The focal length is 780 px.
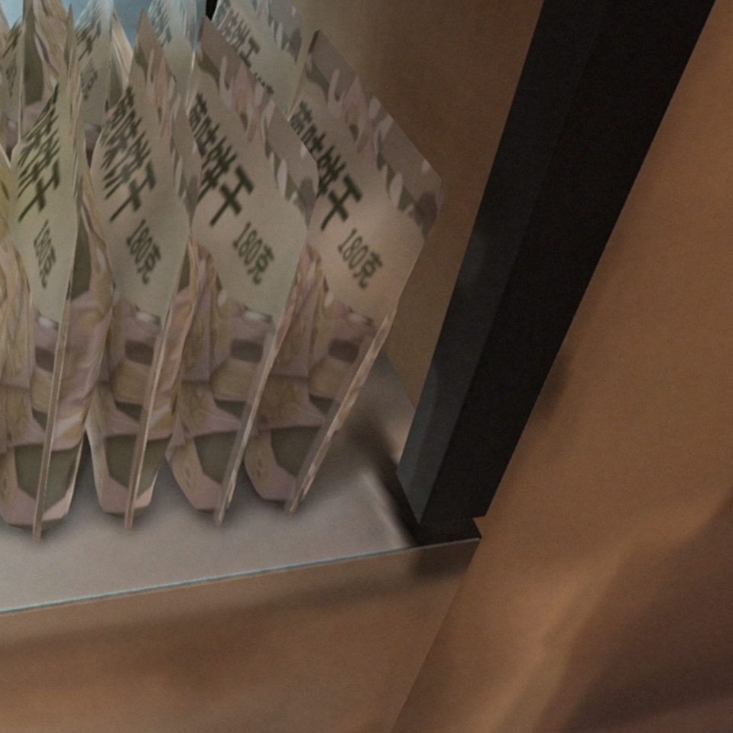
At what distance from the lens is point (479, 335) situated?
289 millimetres

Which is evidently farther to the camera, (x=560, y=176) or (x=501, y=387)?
(x=501, y=387)

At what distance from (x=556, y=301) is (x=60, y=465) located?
0.637ft

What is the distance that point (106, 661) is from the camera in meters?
0.33

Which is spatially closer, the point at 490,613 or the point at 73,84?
the point at 73,84

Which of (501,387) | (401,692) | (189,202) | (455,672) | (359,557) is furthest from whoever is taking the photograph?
(455,672)

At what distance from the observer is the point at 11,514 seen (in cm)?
30.3

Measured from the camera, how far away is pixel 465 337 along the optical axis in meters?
0.30

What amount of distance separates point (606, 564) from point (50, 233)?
1.184 ft

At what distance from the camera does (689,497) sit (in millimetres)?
437

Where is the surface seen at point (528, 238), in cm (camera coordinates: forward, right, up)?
(25.7, 5.3, 4.2)

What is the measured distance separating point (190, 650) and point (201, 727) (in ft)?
0.26

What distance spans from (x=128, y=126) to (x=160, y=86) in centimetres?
3.0

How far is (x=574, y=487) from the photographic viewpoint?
1.278 feet

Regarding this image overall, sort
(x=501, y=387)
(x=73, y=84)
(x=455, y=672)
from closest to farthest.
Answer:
(x=73, y=84), (x=501, y=387), (x=455, y=672)

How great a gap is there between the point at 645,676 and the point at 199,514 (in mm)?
450

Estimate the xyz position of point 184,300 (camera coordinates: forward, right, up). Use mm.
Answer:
(259, -61, 22)

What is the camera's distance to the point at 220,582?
12.30 inches

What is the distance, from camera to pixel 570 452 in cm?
36.8

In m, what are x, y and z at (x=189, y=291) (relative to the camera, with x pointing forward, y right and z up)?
(0.259, -0.059, 0.025)

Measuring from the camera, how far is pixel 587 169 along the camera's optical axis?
24.5cm

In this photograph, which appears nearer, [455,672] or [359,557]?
[359,557]

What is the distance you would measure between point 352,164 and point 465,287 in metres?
0.07
